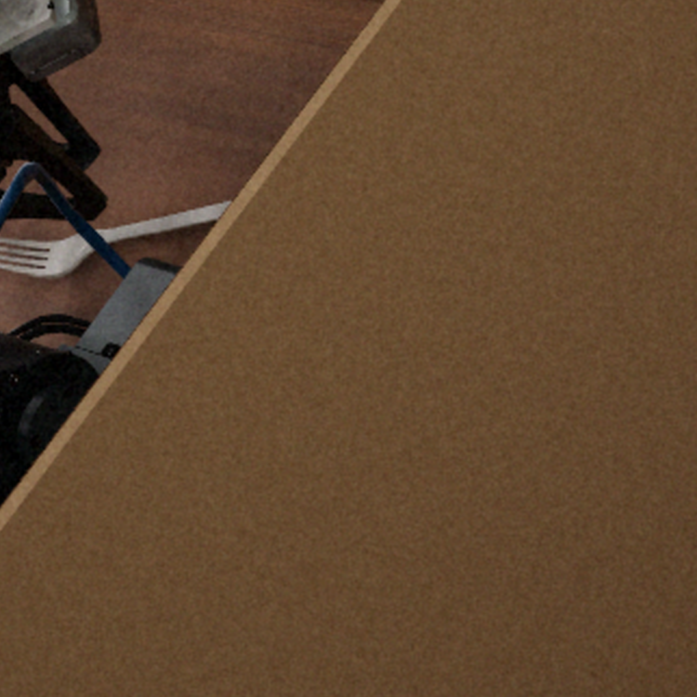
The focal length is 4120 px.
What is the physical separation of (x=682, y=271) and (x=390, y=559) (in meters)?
0.102

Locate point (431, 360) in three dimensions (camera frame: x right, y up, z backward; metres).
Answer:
(0.017, -0.002, -0.827)

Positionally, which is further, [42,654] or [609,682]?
[609,682]

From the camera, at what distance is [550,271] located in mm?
849

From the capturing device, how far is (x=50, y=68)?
1.952m

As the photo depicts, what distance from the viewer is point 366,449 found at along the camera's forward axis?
2.680 feet

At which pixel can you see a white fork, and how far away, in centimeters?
[59,252], 207.2 centimeters

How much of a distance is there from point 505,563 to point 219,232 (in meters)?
0.118

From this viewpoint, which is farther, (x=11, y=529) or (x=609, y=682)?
(x=609, y=682)

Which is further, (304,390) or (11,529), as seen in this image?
(304,390)

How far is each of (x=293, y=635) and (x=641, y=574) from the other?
0.110 m

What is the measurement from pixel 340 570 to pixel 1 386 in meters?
0.673

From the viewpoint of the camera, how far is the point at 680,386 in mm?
890

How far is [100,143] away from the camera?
2.123 m

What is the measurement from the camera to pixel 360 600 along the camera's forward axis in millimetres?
824

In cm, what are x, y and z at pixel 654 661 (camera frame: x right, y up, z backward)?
(6.7, -6.8, -90.1)

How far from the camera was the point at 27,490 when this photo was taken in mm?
750

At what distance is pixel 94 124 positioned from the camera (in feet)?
7.011
